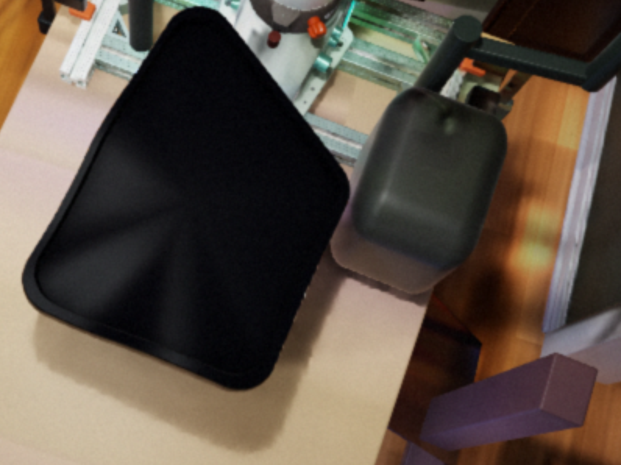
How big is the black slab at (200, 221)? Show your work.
Physical size ≈ 34.3 cm
Edge pixels: (130, 350), (276, 83)
Apparent size = √((276 - 130)² + (350 - 83)²) = 304 px
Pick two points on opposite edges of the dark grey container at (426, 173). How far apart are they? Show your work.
Physical size ≈ 24.6 cm
Edge pixels: (386, 283), (455, 99)
Apparent size = √((455 - 386)² + (283 - 99)²) = 197 px
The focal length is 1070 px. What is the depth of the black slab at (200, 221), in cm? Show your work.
Distance from the camera = focal length · physical size / apparent size = 1070 · 34.3 / 304 = 120.7 cm
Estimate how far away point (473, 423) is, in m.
1.63
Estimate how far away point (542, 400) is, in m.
1.37
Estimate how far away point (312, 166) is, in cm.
119.3
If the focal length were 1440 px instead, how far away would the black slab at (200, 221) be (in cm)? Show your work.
Distance from the camera = focal length · physical size / apparent size = 1440 · 34.3 / 304 = 162.5 cm
